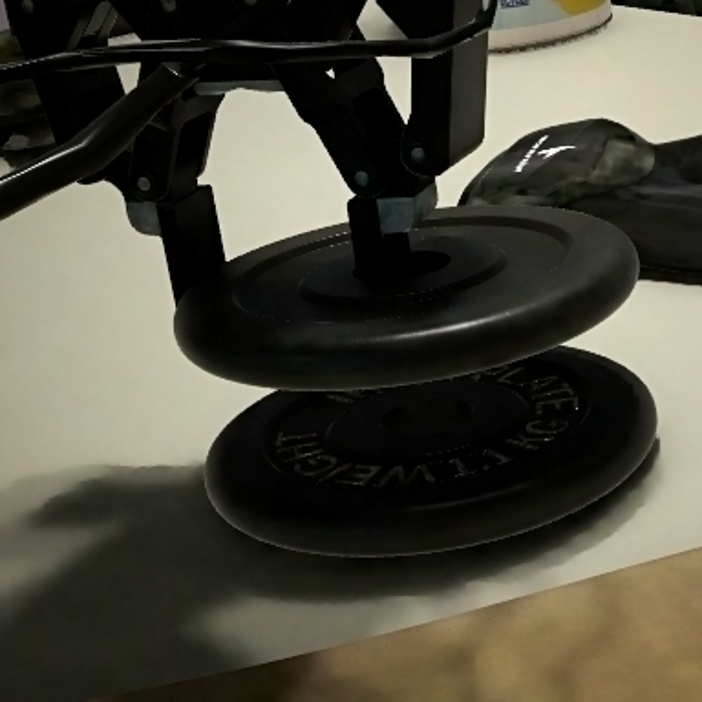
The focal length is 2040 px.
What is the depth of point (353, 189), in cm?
55.9
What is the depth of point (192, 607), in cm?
53.5
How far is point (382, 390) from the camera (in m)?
0.624
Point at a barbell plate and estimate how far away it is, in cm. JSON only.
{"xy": [275, 295], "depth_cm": 57.5}
